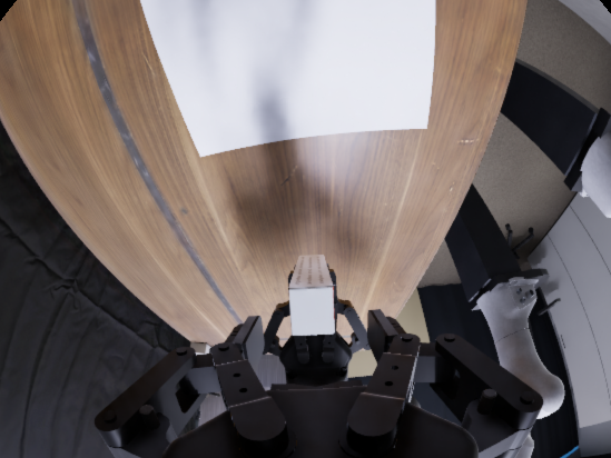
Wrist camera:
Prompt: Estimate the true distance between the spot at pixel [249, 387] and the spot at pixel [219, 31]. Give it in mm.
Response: 276 mm

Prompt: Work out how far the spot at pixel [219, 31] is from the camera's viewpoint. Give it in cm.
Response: 19.2 cm

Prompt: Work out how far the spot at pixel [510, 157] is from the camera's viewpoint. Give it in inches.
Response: 49.0 in

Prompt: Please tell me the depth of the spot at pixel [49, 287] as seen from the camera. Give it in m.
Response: 0.383 m

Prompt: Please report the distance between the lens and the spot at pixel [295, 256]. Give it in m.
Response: 0.467 m

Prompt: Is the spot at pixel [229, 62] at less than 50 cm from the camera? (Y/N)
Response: Y

